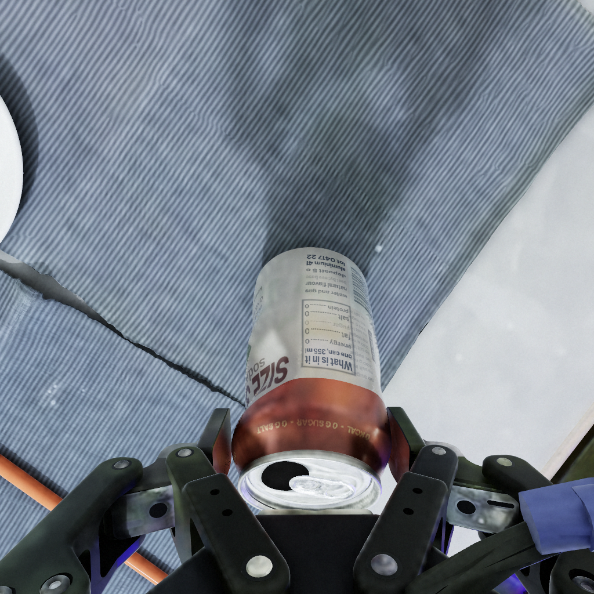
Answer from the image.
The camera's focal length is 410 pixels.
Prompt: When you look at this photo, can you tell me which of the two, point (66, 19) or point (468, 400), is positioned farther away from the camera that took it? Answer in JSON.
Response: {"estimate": "point (468, 400)"}

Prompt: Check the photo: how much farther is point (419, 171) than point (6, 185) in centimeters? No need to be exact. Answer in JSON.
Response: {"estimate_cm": 4}

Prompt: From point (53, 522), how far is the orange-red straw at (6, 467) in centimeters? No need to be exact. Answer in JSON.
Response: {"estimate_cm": 19}

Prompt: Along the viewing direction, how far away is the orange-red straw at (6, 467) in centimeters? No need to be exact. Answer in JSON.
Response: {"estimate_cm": 25}

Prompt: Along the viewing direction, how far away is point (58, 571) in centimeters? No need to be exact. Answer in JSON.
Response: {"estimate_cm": 8}

